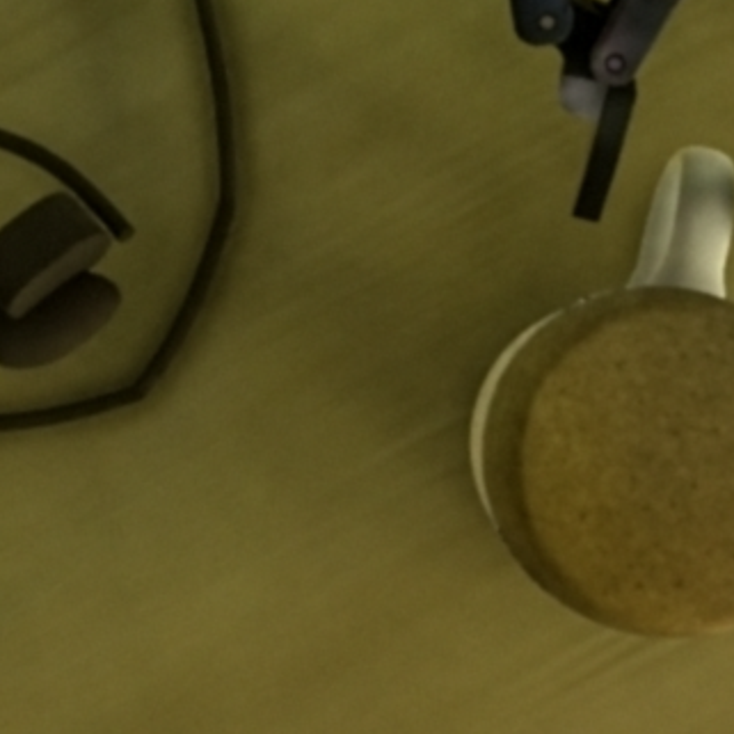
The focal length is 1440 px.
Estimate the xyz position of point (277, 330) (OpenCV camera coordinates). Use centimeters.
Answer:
(-2.8, -1.2, 45.5)

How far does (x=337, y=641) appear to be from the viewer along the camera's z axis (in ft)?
1.485

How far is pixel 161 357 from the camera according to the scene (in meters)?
0.450

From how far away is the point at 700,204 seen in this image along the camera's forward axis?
0.370m

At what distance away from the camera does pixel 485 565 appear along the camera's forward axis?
17.74 inches

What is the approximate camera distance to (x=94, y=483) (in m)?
0.457

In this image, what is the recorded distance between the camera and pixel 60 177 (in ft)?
1.310

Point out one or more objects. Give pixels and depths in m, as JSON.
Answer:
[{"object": "mug", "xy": [613, 488], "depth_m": 0.336}]

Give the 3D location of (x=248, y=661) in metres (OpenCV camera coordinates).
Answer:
(-0.037, 0.091, 0.454)

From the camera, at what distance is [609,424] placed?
336 millimetres

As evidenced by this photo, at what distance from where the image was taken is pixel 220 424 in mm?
455
